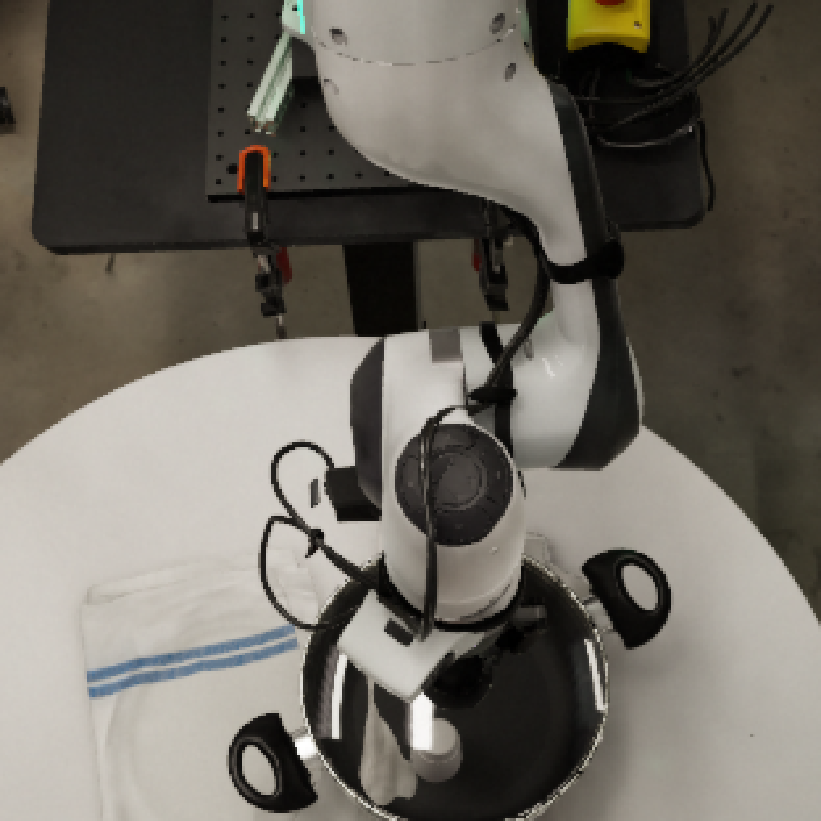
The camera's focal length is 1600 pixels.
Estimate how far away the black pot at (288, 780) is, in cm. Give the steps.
True size ≈ 7.9 cm
Opposite edges: (252, 719), (294, 810)
Size in the image = √((294 − 252)² + (810 − 719)²) = 100 px
Distance from the camera = focal length × true size ÷ size in the image = 1600 × 7.9 ÷ 100 = 126.4 cm
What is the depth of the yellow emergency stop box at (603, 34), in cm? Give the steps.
True size ≈ 7.0 cm
Opposite edges: (568, 33), (649, 37)
Size in the image = √((649 − 568)² + (37 − 33)²) = 81 px
Distance from the camera = focal length × true size ÷ size in the image = 1600 × 7.0 ÷ 81 = 138.3 cm
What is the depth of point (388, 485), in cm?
92.8
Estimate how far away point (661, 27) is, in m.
1.46
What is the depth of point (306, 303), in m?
2.32
